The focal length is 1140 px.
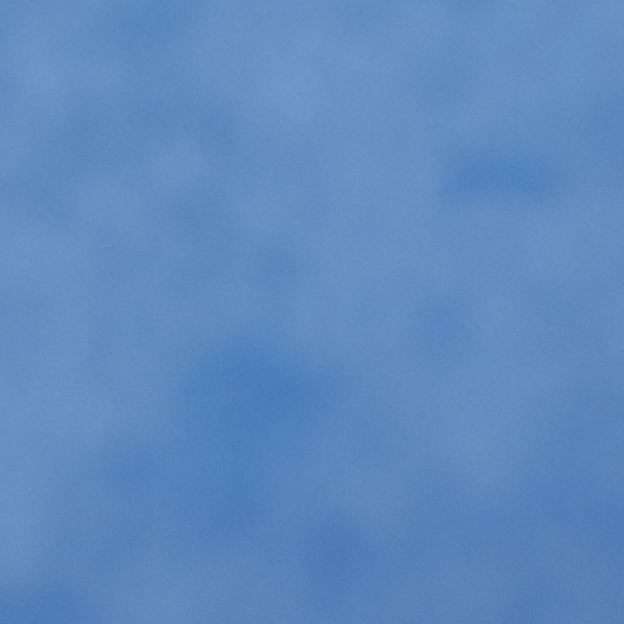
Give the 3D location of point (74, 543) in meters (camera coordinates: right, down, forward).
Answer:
(-0.008, 0.008, 0.037)

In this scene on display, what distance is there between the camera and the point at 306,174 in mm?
42

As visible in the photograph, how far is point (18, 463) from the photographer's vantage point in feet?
0.122

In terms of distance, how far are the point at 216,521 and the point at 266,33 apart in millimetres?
18

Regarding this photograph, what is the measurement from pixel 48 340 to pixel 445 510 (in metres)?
0.015

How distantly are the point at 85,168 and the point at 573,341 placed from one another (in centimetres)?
1.8

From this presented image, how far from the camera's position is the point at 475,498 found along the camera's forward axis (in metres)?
0.038

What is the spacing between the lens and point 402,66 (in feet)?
0.143

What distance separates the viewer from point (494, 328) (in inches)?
1.59

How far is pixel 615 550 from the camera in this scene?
3.8 cm

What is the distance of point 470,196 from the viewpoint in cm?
4.2

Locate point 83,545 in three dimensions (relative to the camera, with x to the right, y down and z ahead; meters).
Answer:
(-0.007, 0.008, 0.037)

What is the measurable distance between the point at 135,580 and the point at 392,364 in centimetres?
1.1

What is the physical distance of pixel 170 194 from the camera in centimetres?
4.1

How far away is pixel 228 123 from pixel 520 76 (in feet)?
0.036

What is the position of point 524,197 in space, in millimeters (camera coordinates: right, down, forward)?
(8, -4, 42)

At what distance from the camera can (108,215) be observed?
4.1 cm
